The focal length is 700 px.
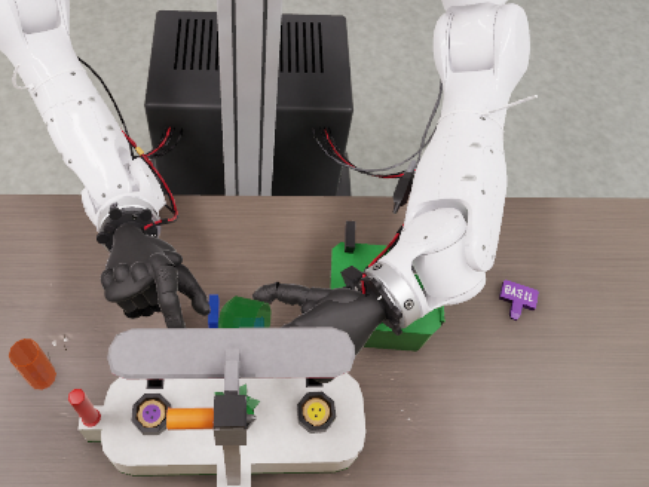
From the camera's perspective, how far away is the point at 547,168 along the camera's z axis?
2118 millimetres

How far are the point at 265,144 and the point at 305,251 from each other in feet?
0.83

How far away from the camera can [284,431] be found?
0.87 metres

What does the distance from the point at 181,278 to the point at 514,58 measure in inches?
19.99

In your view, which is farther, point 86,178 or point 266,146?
point 266,146

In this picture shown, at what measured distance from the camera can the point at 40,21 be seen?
3.072 ft

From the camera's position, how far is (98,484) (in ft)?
2.90

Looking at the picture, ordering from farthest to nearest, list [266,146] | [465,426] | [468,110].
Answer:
[266,146]
[465,426]
[468,110]

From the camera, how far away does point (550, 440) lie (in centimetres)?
96.9

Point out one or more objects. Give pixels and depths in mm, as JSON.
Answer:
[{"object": "lamp", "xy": [146, 346], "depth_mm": 670}, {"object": "vial", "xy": [31, 367], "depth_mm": 861}]

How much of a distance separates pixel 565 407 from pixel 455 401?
15.0 centimetres

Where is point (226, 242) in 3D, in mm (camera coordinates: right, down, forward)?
(-149, -2, 1061)

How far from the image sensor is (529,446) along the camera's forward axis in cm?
96.2

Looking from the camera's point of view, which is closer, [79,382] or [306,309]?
[306,309]

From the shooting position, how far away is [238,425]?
589 mm

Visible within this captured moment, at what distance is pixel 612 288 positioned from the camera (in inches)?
42.83

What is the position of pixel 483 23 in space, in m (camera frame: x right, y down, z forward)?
(0.207, -0.287, 0.904)

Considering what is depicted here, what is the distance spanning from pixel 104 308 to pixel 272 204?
0.978 ft
